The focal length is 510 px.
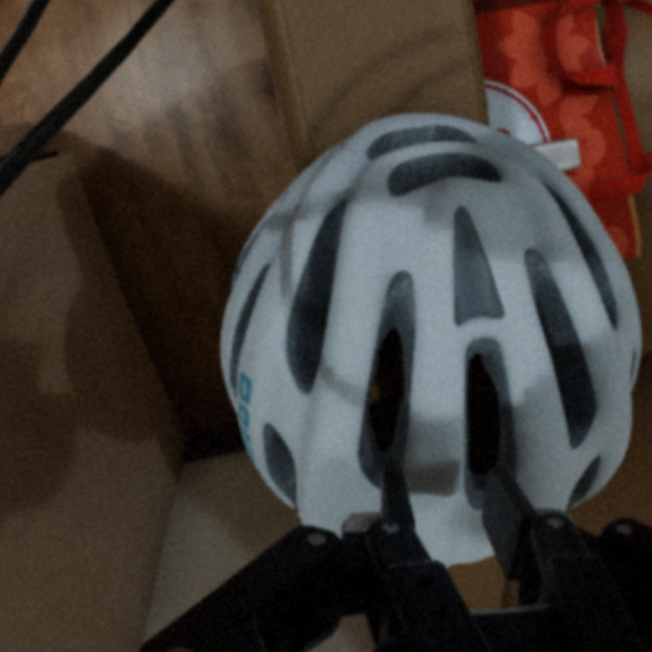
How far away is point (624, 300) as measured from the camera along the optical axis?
0.18 metres

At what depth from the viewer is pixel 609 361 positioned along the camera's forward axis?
0.17 metres

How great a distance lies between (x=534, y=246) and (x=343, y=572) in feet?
0.40

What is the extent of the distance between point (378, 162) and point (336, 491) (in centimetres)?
12.4

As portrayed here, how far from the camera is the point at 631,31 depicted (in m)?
0.40

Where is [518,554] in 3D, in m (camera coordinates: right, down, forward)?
(0.053, 0.062, 0.123)

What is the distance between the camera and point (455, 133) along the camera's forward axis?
198 millimetres

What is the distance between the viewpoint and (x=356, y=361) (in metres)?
0.17

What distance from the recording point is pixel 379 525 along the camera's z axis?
115 mm

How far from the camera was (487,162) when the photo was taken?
0.567ft

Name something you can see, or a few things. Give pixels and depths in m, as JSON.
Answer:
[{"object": "orange bag", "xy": [527, 47], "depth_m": 0.395}, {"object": "white bike helmet", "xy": [309, 282], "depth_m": 0.184}]

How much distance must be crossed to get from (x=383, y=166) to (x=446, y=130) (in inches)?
1.89

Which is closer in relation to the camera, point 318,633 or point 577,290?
point 318,633

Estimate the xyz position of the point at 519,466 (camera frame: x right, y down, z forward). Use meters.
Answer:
(0.074, 0.052, 0.179)

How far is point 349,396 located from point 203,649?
10.9 cm

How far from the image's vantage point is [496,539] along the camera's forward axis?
0.14 metres

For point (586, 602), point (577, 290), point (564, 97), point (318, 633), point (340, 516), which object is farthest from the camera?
point (564, 97)

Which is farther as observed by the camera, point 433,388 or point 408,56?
point 408,56
